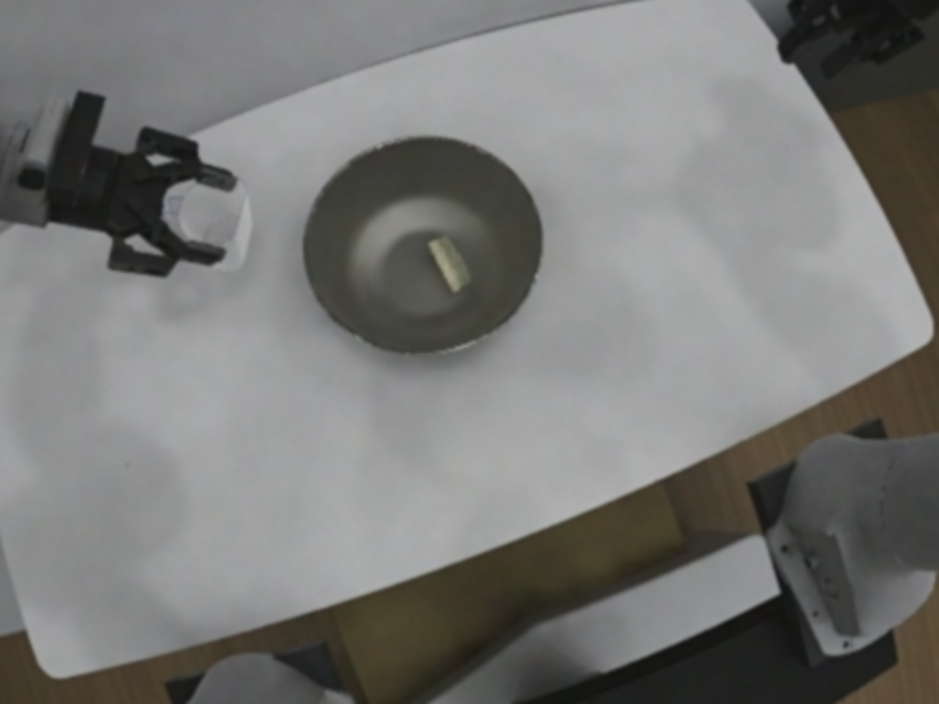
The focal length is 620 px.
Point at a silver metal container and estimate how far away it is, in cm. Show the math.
Location: (354, 213)
Edges: (302, 245), (543, 245)
Apparent size = 543 − 302 = 241 px
Physical size ≈ 22.0 cm
Depth = focal length × physical size ÷ apparent size = 620 × 22.0 ÷ 241 = 56.6 cm
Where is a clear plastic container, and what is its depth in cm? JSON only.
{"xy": [215, 211], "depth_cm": 58.0}
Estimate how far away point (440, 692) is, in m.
0.946
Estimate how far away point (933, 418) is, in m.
1.306
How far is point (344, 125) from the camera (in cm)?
67.0
